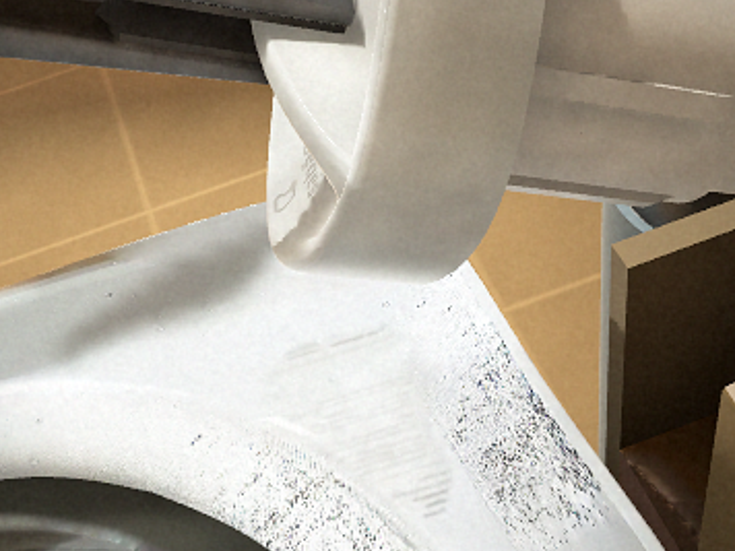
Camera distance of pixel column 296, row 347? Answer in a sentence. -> That's 0.566 m.
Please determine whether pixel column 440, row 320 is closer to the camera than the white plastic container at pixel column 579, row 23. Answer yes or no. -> No.
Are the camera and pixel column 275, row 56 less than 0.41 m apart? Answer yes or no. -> Yes.
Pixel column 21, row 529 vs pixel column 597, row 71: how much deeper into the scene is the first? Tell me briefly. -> Around 0.355 m, I think.
